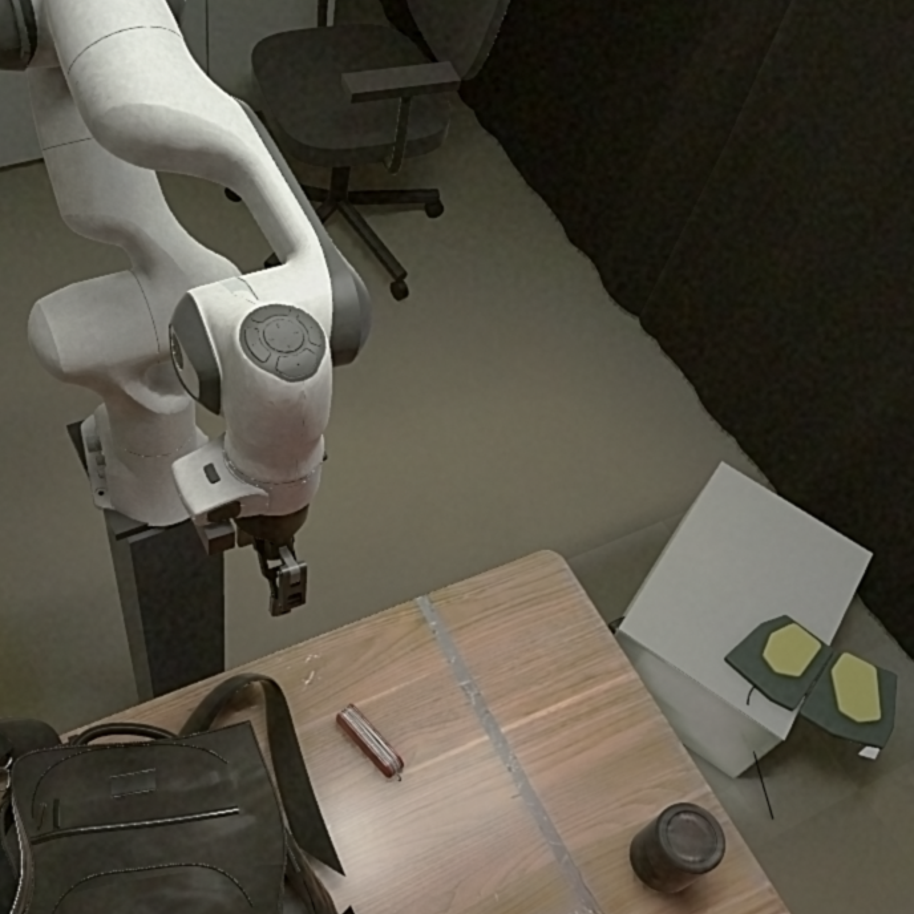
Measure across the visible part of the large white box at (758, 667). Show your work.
Real span: about 59.7 cm
Edges: (698, 754), (847, 539)
Span in the image = sqrt((847 - 698)^2 + (754 - 539)^2) = 262 px
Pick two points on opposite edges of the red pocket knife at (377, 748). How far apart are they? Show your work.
Real span: about 10.2 cm
Edges: (342, 710), (397, 771)
Span in the image = sqrt((397 - 342)^2 + (771 - 710)^2) = 82 px
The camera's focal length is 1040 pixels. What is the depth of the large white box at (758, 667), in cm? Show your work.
Depth = focal length * real span / span in the image = 1040 * 59.7 / 262 = 237.0 cm
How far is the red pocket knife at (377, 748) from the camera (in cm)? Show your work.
Depth = focal length * real span / span in the image = 1040 * 10.2 / 82 = 129.4 cm
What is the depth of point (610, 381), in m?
2.860
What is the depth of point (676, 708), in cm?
224.4
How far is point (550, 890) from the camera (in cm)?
125.3
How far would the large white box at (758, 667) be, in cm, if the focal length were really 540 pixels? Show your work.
Depth = focal length * real span / span in the image = 540 * 59.7 / 262 = 123.0 cm
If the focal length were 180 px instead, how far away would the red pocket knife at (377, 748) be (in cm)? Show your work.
Depth = focal length * real span / span in the image = 180 * 10.2 / 82 = 22.4 cm
